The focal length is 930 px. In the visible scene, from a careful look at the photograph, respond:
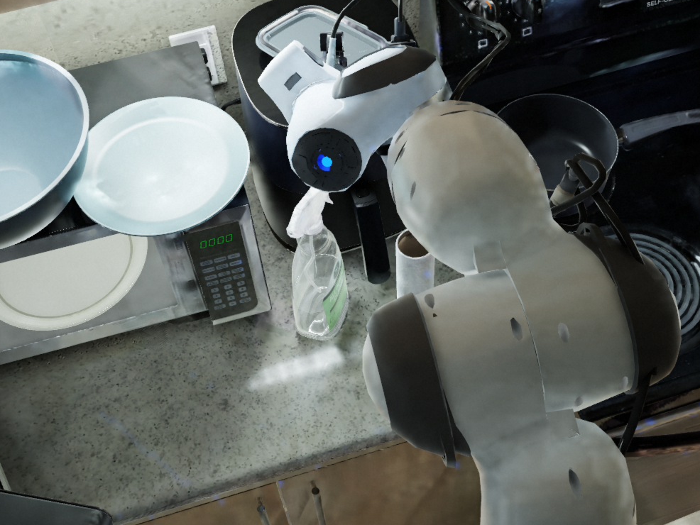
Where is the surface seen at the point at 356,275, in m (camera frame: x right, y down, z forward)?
(0.011, 0.021, 1.460)

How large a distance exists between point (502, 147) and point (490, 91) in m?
0.919

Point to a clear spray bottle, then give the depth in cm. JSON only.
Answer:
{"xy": [324, 297], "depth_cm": 130.7}

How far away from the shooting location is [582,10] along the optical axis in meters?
1.432

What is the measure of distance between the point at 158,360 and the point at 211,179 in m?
0.331

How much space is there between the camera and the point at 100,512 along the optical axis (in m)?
0.794

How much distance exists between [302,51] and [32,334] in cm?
64.0

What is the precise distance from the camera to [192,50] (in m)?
1.357

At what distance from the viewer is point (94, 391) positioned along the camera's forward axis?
1367 millimetres

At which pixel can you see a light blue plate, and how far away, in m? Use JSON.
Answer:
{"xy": [189, 159], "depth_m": 1.230}

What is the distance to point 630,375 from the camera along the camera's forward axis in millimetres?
617

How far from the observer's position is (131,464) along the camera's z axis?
1299 millimetres

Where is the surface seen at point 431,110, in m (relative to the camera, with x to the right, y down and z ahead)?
(0.064, -0.120, 0.733)

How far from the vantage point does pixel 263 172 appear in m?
1.382

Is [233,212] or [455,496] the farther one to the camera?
[455,496]

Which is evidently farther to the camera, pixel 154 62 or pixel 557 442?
pixel 154 62

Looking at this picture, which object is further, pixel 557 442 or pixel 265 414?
pixel 265 414

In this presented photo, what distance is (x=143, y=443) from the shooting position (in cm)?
131.6

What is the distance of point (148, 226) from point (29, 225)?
147 mm
